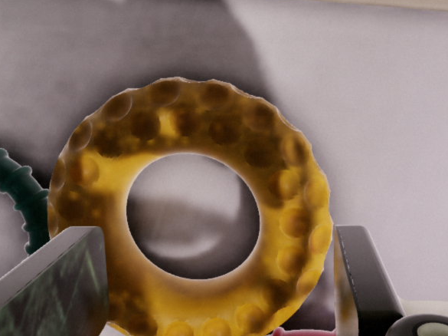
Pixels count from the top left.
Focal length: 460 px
<question>Tell me how much farther the gripper must advance to line up with the thick orange-yellow ring seen at x=256, y=133. (in cm)</question>
<answer>3.3</answer>
<question>Is the thick orange-yellow ring seen at x=256, y=133 on the gripper's line, within 3.6 cm?</question>
<answer>yes</answer>
<question>From the camera's perspective on the wrist, up or down to point at the point at x=177, y=331?</question>
<answer>down</answer>
<question>If the gripper were to line up with the point at x=177, y=331, would it shift left or right?</question>
<answer>left</answer>
<question>How far into the scene is the point at x=177, y=331, counting from the camera? (in cm)</question>
<answer>14.3</answer>
